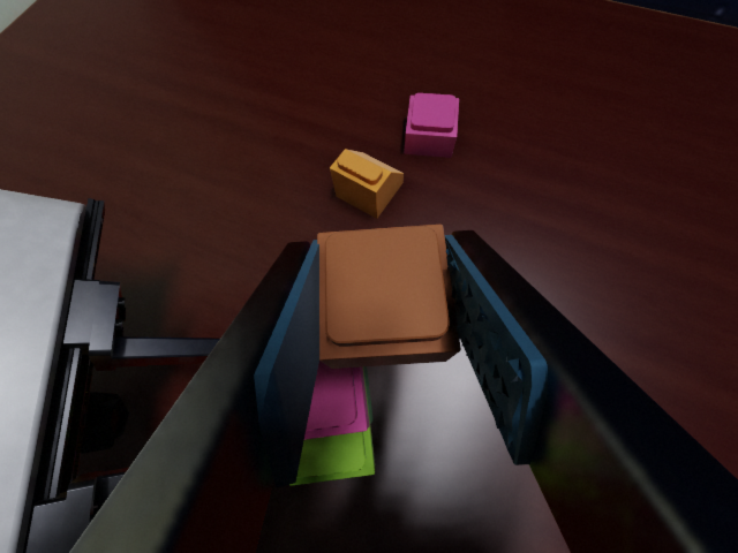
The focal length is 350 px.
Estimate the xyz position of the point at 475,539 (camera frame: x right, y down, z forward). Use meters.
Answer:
(0.048, 0.120, 0.157)

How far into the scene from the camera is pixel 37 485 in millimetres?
101

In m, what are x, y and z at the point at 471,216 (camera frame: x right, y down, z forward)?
(0.063, -0.038, 0.215)

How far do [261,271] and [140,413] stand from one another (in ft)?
0.319

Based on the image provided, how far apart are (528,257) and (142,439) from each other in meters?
0.232

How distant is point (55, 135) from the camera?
0.828 ft

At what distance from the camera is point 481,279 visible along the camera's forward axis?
0.209 ft

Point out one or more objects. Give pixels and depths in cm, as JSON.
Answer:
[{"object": "pink brick", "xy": [436, 139], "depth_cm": 21.7}, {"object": "brown brick", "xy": [374, 289], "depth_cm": 7.6}, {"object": "yellow sloped brick", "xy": [353, 174], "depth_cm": 19.3}]

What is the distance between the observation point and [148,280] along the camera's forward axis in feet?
0.685

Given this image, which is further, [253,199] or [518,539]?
[253,199]

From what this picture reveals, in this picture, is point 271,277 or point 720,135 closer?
point 271,277

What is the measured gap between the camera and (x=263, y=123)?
0.813 feet

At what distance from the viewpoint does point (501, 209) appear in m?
0.216

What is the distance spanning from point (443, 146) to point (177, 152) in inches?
7.21

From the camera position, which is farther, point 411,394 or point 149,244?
point 149,244

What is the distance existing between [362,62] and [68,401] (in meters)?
0.271

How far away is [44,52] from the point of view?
284 mm

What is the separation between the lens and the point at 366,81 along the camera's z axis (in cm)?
25.8
